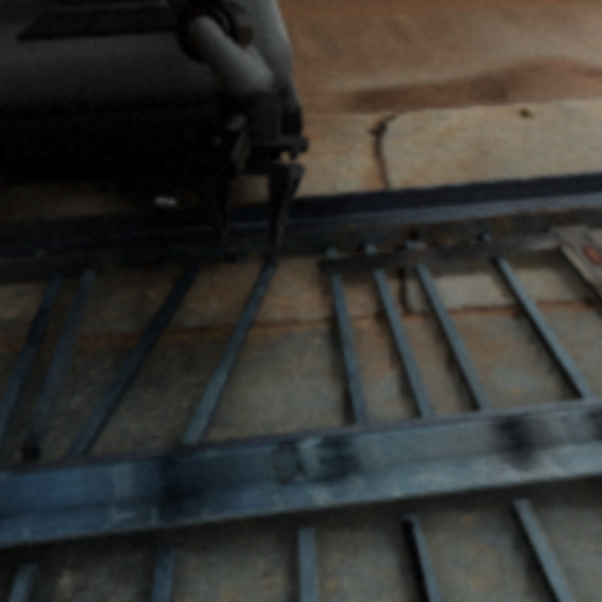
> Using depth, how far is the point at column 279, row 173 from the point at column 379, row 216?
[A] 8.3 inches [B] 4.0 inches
A
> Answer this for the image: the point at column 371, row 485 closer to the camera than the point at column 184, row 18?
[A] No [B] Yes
B
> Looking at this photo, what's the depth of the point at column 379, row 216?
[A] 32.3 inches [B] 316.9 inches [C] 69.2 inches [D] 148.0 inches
A
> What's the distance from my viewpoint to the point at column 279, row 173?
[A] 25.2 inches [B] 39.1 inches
A
